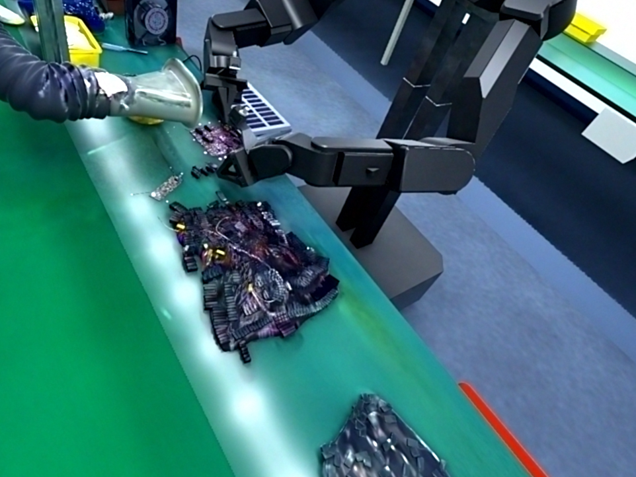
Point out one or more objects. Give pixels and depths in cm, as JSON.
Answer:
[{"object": "grey fume hood", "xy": [38, 86], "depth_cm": 57.8}]

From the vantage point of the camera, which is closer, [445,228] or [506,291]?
[506,291]

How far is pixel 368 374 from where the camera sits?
624 mm

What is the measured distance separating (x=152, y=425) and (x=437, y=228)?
74.33 inches

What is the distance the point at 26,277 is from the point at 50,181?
0.668 ft

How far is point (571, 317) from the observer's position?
1.990 m

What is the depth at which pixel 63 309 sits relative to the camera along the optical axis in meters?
0.559

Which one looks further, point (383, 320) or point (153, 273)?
point (383, 320)

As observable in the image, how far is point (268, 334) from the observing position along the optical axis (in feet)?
2.020

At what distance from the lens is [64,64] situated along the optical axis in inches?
24.50

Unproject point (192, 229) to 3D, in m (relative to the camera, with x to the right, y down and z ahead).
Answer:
(-0.218, -0.015, 0.696)

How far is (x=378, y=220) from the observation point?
1.432 m

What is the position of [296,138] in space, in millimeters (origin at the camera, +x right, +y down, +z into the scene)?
(-37, -174, 697)

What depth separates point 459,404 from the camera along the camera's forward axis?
0.634 metres

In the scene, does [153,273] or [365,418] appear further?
[153,273]

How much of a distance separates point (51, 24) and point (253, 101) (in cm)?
85.6

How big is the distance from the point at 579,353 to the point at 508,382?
48.7cm

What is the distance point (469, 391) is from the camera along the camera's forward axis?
1008mm
